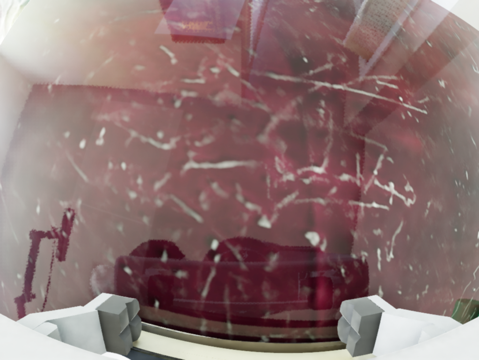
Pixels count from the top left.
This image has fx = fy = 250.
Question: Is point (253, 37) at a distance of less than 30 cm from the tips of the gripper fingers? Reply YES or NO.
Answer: YES

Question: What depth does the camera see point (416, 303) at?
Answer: 9.5 cm

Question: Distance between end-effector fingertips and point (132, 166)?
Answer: 8.4 cm

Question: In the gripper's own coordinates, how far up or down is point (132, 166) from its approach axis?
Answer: 6.1 cm up

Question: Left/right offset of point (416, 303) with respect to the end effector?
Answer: 9.4 cm right

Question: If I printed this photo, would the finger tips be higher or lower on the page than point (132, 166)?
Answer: lower

